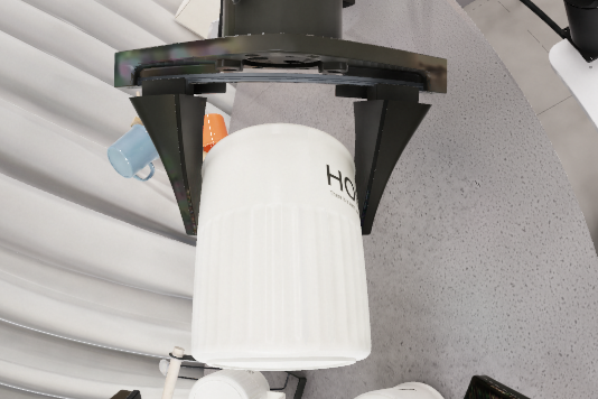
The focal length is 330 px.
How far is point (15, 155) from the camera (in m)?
0.479
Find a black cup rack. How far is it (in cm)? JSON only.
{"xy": [166, 370], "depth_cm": 40.4}
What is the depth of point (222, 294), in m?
0.113
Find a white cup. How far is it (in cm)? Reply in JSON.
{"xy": [279, 242], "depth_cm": 11.6}
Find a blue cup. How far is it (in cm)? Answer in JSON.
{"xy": [130, 159], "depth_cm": 49.0}
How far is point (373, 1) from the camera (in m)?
0.633
